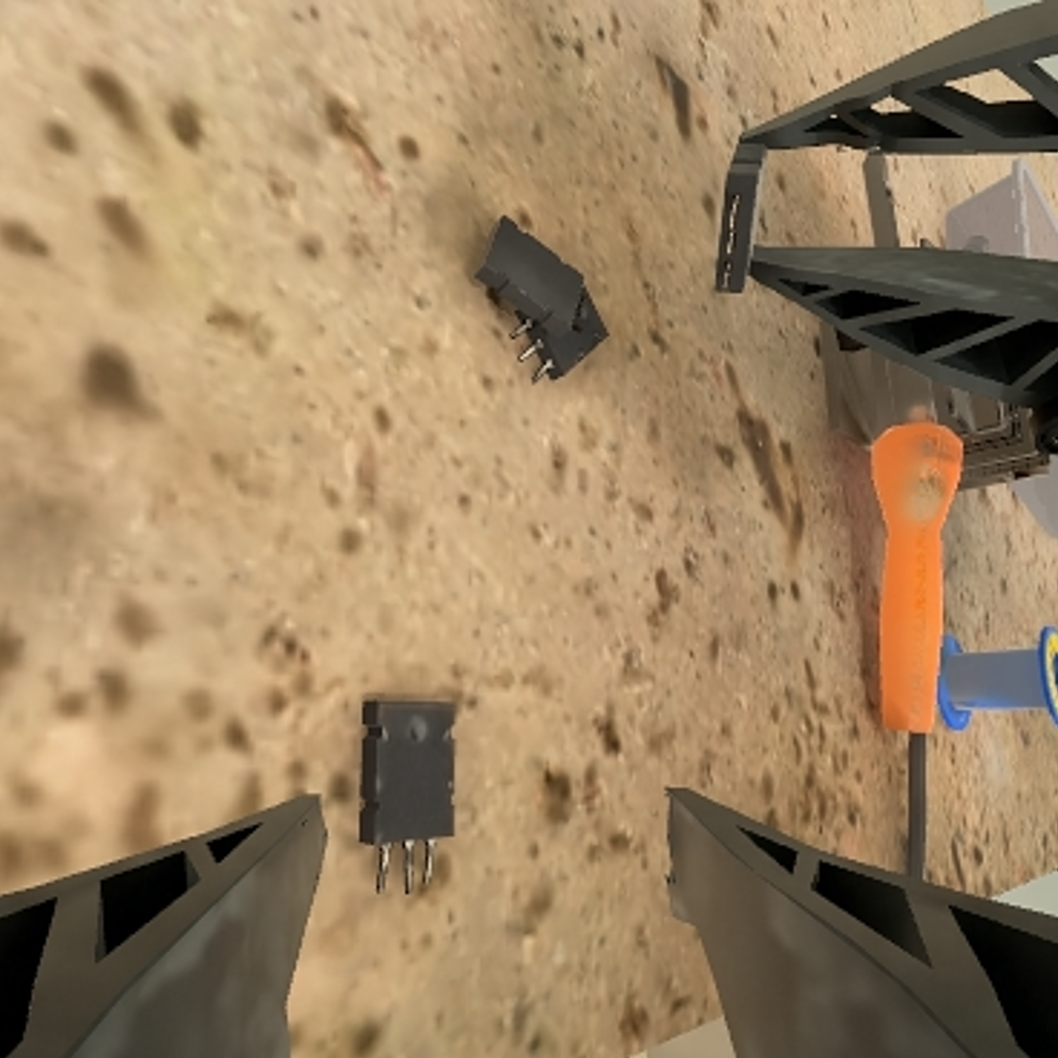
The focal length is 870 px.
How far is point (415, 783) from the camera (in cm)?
16.2
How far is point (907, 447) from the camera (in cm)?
31.3
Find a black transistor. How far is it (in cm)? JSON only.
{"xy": [395, 746], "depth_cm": 16.0}
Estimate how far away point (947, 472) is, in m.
0.311
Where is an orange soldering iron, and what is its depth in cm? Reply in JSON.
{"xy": [907, 622], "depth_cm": 31.1}
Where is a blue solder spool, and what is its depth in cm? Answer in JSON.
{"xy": [1007, 691], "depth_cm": 35.7}
